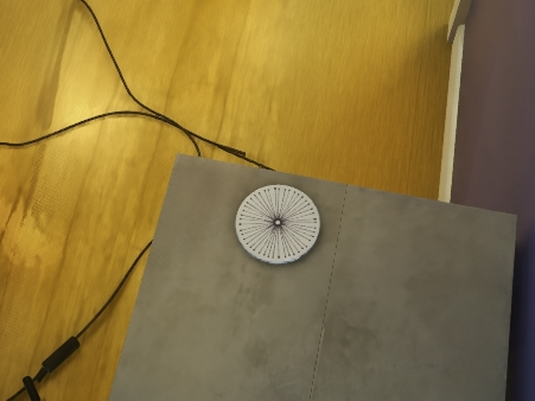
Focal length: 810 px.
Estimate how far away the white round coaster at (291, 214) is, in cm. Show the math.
True span ≈ 10.4 cm
Opposite edges: (236, 224), (320, 224)
Span in pixels = 320 − 236 = 84 px
Depth = focal length × true span ÷ span in pixels = 810 × 10.4 ÷ 84 = 100.3 cm
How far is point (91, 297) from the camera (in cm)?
174.3
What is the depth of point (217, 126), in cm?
193.2
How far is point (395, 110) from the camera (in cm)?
195.5
